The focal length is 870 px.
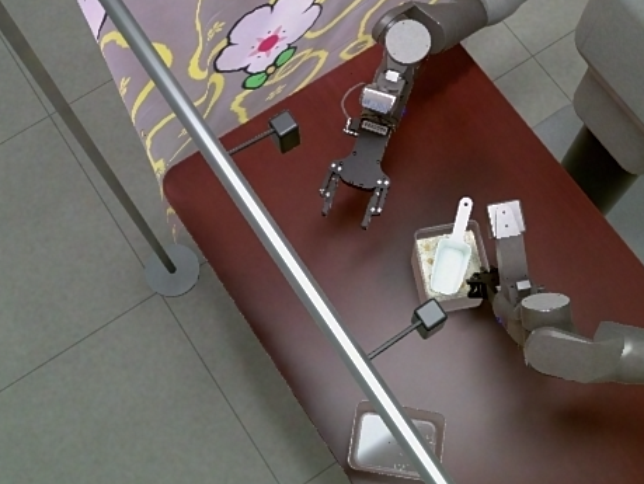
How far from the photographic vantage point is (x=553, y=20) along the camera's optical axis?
2445mm

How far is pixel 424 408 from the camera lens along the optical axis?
139.4 cm

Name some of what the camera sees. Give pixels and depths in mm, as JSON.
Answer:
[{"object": "white plastic scoop", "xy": [451, 263], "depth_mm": 1359}]

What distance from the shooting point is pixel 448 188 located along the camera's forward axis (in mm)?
1508

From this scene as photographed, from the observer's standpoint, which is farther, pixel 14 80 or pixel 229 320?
pixel 14 80

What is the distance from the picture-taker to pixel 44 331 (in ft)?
7.242

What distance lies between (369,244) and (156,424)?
0.920 m

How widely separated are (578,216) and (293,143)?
1077mm

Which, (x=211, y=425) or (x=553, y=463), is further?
(x=211, y=425)

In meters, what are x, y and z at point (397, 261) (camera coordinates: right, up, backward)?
(0.127, -0.033, -1.470)

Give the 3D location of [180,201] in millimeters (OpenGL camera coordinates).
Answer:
(-245, 71, -1513)

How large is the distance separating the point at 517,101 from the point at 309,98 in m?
0.983

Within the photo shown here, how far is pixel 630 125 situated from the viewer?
1266 mm

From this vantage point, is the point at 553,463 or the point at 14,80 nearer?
the point at 553,463

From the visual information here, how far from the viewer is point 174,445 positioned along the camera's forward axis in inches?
83.21

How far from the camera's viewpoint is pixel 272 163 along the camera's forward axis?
1531 millimetres

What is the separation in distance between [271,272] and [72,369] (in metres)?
0.925

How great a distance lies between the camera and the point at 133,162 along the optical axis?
234.4 centimetres
